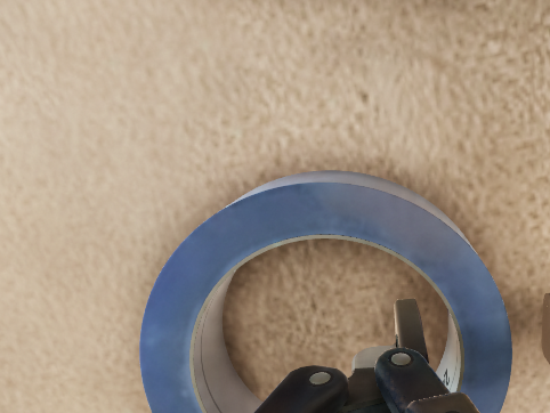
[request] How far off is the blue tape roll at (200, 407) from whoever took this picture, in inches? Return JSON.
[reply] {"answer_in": 6.2}
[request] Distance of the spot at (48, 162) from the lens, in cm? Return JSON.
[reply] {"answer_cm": 18.1}
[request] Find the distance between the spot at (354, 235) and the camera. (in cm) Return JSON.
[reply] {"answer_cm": 13.9}
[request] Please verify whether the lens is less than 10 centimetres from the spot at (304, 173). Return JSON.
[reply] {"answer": false}
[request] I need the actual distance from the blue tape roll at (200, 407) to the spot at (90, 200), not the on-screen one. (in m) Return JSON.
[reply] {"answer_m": 0.075}
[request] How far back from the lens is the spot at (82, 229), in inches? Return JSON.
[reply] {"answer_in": 7.2}
